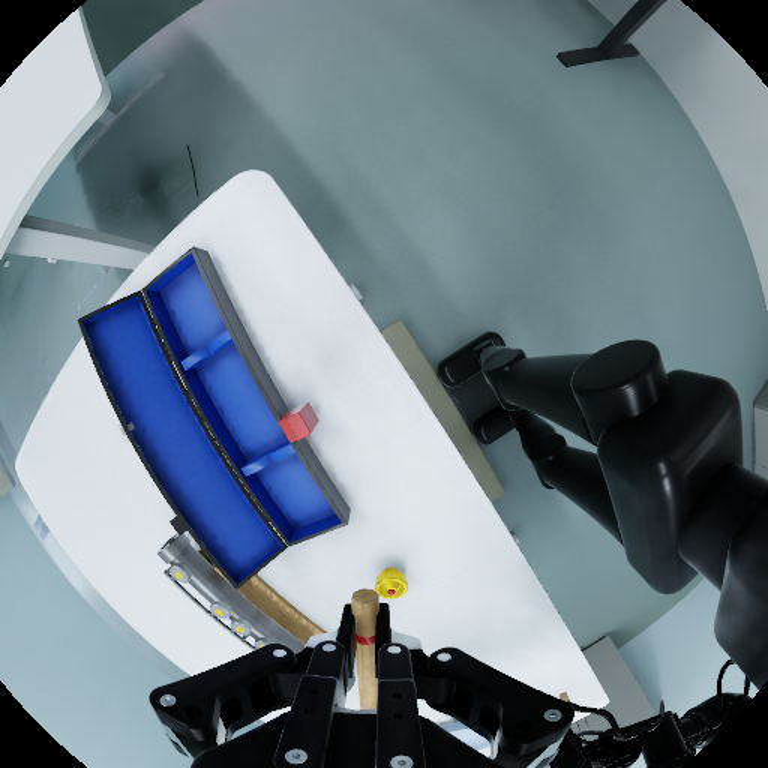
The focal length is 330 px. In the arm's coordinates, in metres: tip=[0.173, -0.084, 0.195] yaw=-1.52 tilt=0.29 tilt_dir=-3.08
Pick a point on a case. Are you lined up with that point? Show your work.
Case: at (153, 432)
Going straight down, the gripper lands at: (373, 491)
Gap right in the image ≈ -0.174 m
Gap up in the image ≈ 0.063 m
Image right, in the arm's axes = (cos(yaw), sin(yaw)) = (cos(-1.52), sin(-1.52)) = (0.051, -0.999)
Image up, in the arm's axes = (-sin(yaw), cos(yaw)) = (0.999, 0.051)
Move = gap right × image right + gap up × image up = -0.174 × (0.051, -0.999) + 0.063 × (0.999, 0.051) = (0.054, 0.177) m
Target = tip + move = (0.173, -0.084) + (0.054, 0.177) = (0.227, 0.093) m
Distance to move = √(0.054² + 0.177²) = 0.185 m
Lined up (within 0.02 m)? 0.185 ≥ 0.02, so no
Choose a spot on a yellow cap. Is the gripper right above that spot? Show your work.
Yellow cap: at (392, 576)
Going straight down, the gripper lands at: (373, 491)
Gap right in the image ≈ 0.017 m
Gap up in the image ≈ -0.082 m
Image right, in the arm's axes = (cos(yaw), sin(yaw)) = (cos(-1.52), sin(-1.52)) = (0.051, -0.999)
Image up, in the arm's axes = (-sin(yaw), cos(yaw)) = (0.999, 0.051)
Move = gap right × image right + gap up × image up = 0.017 × (0.051, -0.999) + (-0.082) × (0.999, 0.051) = (-0.081, -0.021) m
Target = tip + move = (0.173, -0.084) + (-0.081, -0.021) = (0.092, -0.105) m
Distance to move = √((-0.081)² + (-0.021)²) = 0.084 m
Lined up (within 0.02 m)? 0.084 ≥ 0.02, so no
